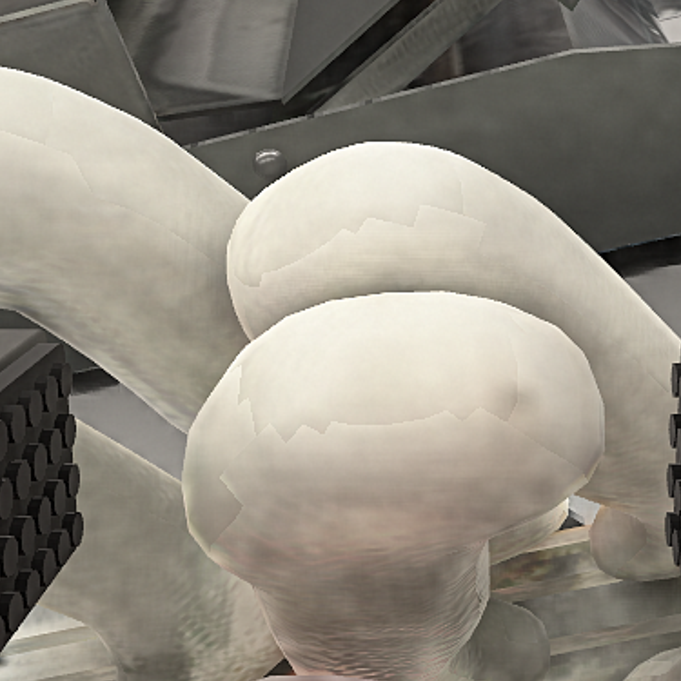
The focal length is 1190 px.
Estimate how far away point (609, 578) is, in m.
0.226
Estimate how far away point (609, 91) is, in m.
0.260
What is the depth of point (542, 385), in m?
0.108
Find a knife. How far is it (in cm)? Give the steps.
Position in the image: (362, 509)
Edges: (183, 459), (557, 506)
Size in the image = sqrt((557 - 183)**2 + (506 - 459)**2) = 377 px
Physical size ~ 3.6 cm
Depth = focal length * physical size / size in the image = 1190 * 3.6 / 377 = 11.4 cm
